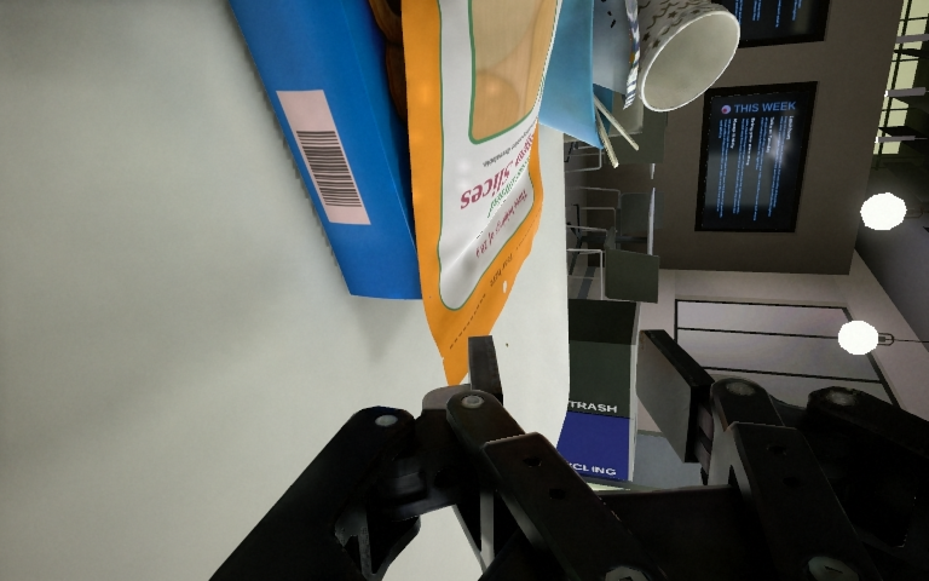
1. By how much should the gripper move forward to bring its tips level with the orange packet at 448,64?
1.8 inches
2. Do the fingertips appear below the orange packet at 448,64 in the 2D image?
Yes
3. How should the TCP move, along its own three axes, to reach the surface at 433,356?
1.7 inches to the left; 2.8 inches down; 6.3 inches forward
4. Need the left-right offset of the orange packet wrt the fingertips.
1.3 inches to the left
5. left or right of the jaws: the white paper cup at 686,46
Right
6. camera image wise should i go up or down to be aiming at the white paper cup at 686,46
Up
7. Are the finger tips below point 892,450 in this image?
No
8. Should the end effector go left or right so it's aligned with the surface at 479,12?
Left
